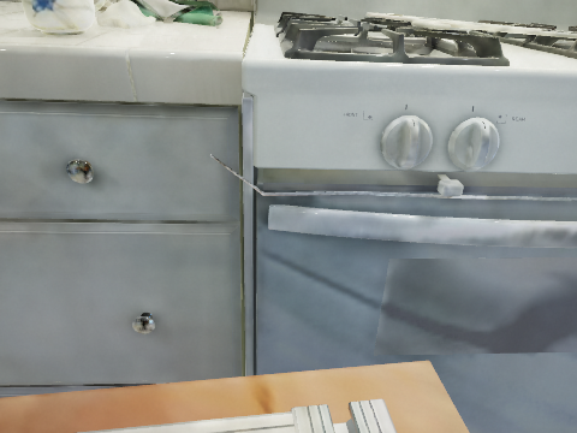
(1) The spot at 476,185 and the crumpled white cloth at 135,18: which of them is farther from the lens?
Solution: the crumpled white cloth at 135,18
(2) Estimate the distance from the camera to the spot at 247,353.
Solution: ~61.4 cm
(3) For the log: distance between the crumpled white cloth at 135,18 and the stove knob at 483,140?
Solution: ~52.6 cm
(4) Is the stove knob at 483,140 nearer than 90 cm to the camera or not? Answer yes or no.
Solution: yes
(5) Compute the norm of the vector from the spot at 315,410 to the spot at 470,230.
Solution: ~36.6 cm
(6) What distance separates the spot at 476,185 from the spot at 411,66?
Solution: ~15.8 cm
